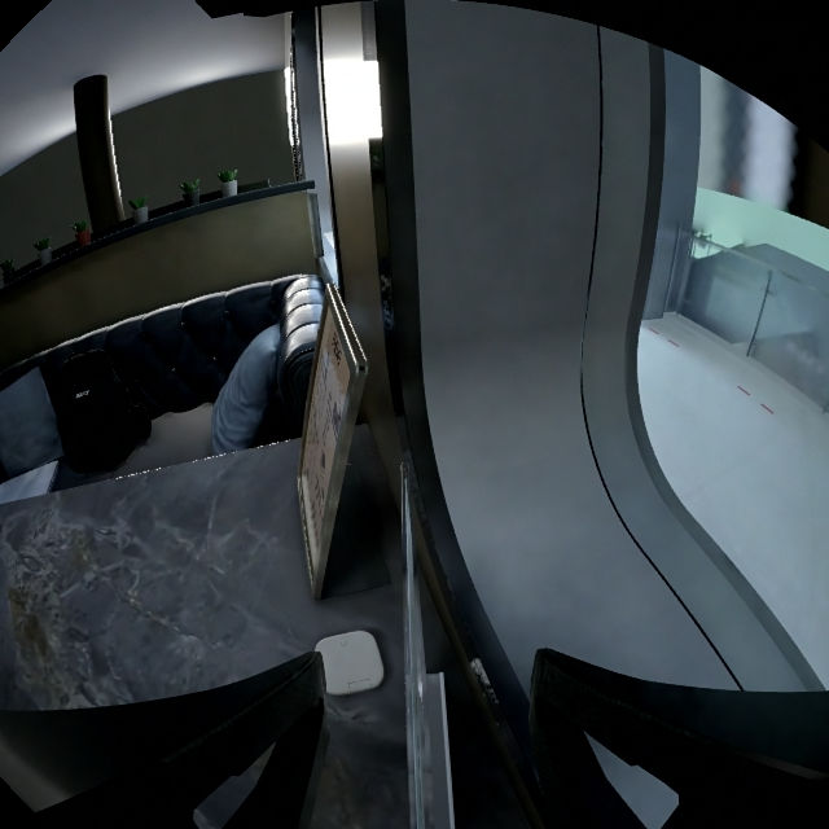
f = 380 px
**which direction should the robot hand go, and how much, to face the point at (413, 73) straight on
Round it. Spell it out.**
left by zero centimetres, up by twenty-seven centimetres

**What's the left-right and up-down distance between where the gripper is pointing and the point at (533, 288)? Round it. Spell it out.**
right by nine centimetres, up by sixteen centimetres

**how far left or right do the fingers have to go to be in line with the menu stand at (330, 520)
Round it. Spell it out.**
left by eight centimetres

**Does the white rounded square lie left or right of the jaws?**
left

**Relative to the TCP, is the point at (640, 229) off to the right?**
yes

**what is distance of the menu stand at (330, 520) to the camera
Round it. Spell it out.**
thirty-two centimetres

